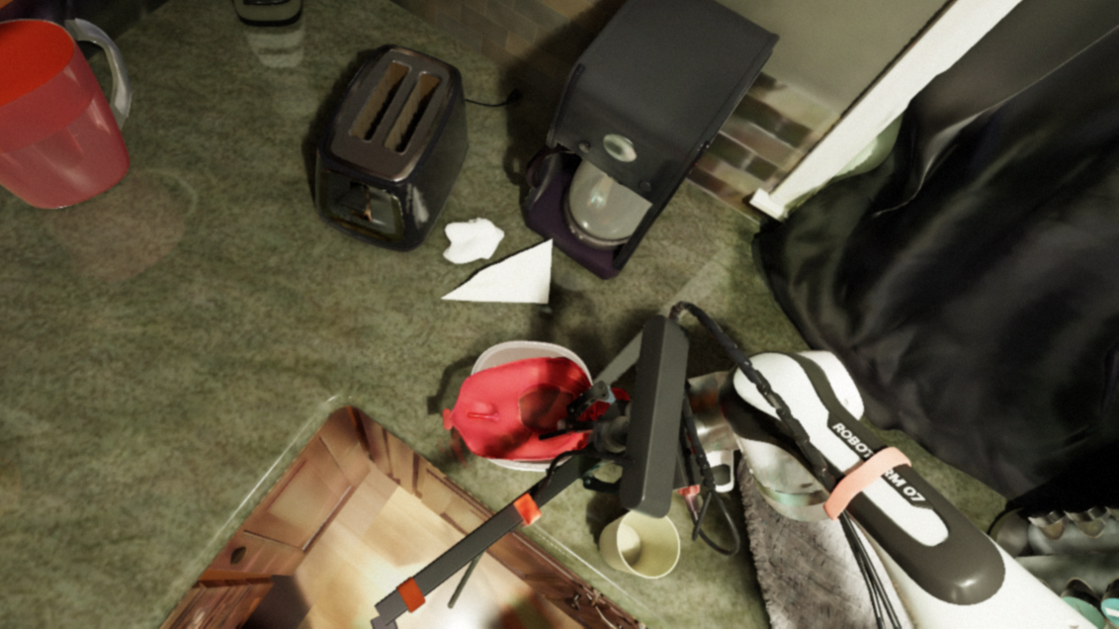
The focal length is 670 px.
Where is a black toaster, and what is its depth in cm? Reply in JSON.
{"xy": [373, 185], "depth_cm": 91.4}
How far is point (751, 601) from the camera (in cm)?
88.3
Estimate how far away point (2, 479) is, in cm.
85.9
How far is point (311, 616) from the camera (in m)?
1.61
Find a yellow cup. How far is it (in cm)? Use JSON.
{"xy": [645, 539], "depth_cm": 88.1}
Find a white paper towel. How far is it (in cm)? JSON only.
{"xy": [521, 271], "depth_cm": 103.8}
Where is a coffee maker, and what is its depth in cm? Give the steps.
Position in the image: (657, 45)
Opposite edges: (568, 72), (696, 162)
Size in the image = sqrt((696 - 568)**2 + (162 - 72)**2) = 156 px
Actual size ~ 18.4 cm
Depth = focal length * actual size / size in the image = 670 * 18.4 / 156 = 79.0 cm
